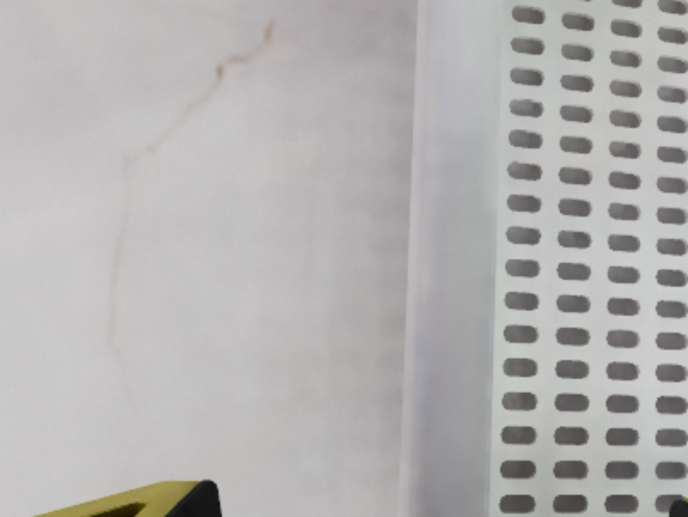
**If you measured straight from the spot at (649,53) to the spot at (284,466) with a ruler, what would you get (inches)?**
6.5 in

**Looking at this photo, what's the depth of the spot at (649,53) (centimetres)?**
23.2 cm

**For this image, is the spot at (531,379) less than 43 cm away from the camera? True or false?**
true

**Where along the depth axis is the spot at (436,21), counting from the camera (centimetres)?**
11.6 cm

